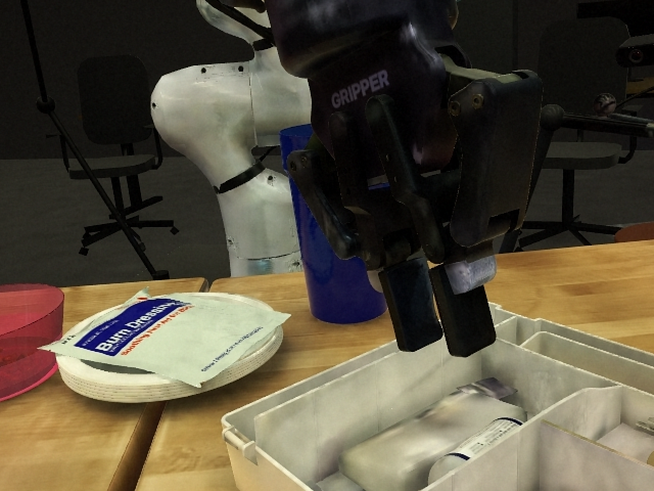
how far behind the spot at pixel (233, 452), depth-wise, is the spot at pixel (551, 105)? Answer in a sentence.
Relative to the spot at pixel (233, 452), the spot at pixel (551, 105) is further back by 22.7 inches.
how far away is the white packet near (170, 330) from the camera in this shot
Answer in a sentence.
From where the picture was taken, the white packet near (170, 330) is about 17.8 inches away.
Distance of the spot at pixel (424, 59) from the lens? Answer in a sentence.
The range from the camera to the spot at pixel (424, 59) is 9.1 inches.
What's the camera's distance to the spot at pixel (504, 139)? Answer in a sentence.
The scene depth at the spot at pixel (504, 139) is 8.6 inches.
What's the spatial distance between the white packet near (170, 330) and the spot at pixel (233, 452)? Answer in a sentence.
The real-world distance between the white packet near (170, 330) and the spot at pixel (233, 452) is approximately 5.8 inches.
Could you work out the distance between the spot at pixel (274, 350) and the spot at pixel (550, 403)? Answer in a sentence.
A straight line from the spot at pixel (274, 350) to the spot at pixel (550, 403) would be 7.2 inches long.
How far does the camera sit from the spot at pixel (274, 350)? Answer in a sentence.
From where the picture was taken, the spot at pixel (274, 350) is about 17.7 inches away.
